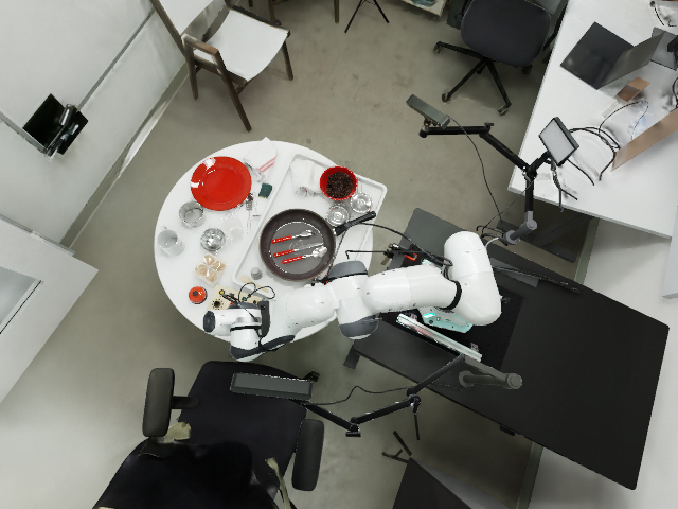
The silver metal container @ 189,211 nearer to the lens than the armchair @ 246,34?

yes

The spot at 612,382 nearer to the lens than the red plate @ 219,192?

yes

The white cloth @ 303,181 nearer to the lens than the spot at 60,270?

yes

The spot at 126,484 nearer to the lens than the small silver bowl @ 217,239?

yes

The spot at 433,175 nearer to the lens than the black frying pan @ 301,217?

no

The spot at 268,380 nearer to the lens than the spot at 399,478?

yes

